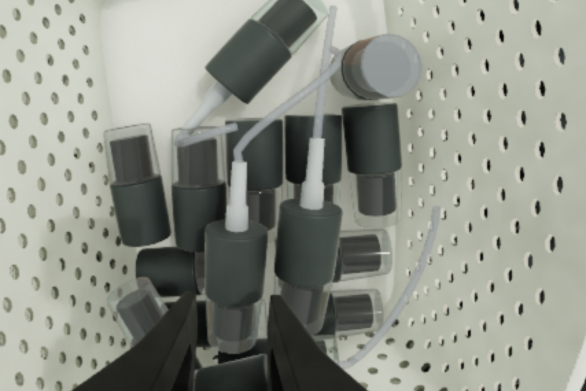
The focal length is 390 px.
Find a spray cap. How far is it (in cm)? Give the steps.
Pixel: (136, 146)
Opposite edges: (125, 126), (147, 245)
Span in the image = sqrt((147 - 125)^2 + (245 - 126)^2) = 121 px
Physical span: about 4.3 cm
Distance = focal length * physical span / span in the image = 390 * 4.3 / 121 = 13.9 cm
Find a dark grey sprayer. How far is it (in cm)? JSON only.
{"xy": [228, 297], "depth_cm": 12.2}
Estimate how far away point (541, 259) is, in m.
0.08
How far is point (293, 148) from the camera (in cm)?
12.9
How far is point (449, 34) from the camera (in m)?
0.10
